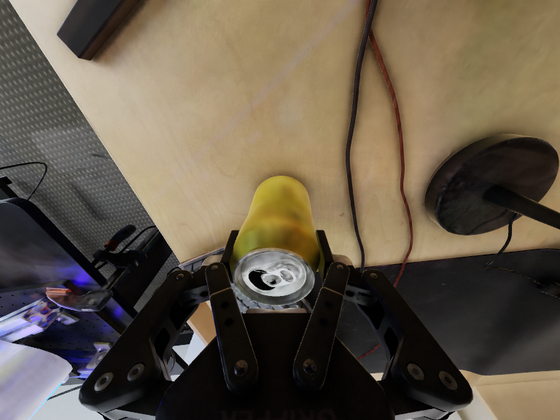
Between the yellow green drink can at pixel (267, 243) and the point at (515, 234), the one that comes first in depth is the yellow green drink can at pixel (267, 243).
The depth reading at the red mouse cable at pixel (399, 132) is 19.0 centimetres.
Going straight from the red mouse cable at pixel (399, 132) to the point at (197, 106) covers 20.6 centimetres.
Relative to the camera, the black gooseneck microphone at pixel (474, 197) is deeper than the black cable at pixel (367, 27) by 6.0 centimetres.
